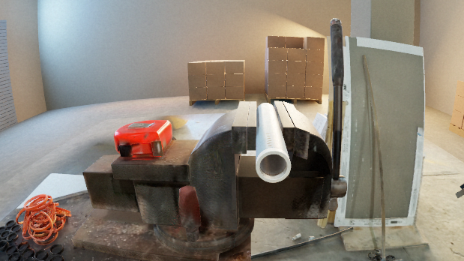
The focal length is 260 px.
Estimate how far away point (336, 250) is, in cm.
141.7
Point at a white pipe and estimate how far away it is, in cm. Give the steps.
Location: (286, 170)
Edge pixels: (273, 147), (273, 183)
Apparent span = 183 − 147 = 36 px
Actual span ≈ 2.8 cm
Distance = focal length × actual span / apparent span = 260 × 2.8 / 36 = 20.2 cm
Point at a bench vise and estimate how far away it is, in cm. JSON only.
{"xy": [205, 207], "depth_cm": 32.9}
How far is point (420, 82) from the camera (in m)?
1.37
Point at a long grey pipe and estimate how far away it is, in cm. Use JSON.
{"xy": [283, 248], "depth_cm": 142.4}
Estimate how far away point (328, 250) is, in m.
1.42
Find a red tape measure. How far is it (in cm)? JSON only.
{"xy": [125, 140], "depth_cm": 30.8}
